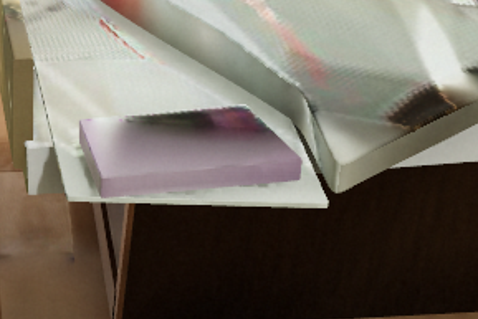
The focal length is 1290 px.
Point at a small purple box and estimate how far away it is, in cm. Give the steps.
Location: (202, 161)
Opposite edges: (86, 159), (284, 141)
Apparent size = √((284 − 86)² + (159 − 141)²) = 199 px
Physical size ≈ 5.1 cm
Distance from the camera = focal length × physical size / apparent size = 1290 × 5.1 / 199 = 33.1 cm
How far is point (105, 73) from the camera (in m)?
0.374
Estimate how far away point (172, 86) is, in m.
0.367
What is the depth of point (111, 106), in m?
0.359
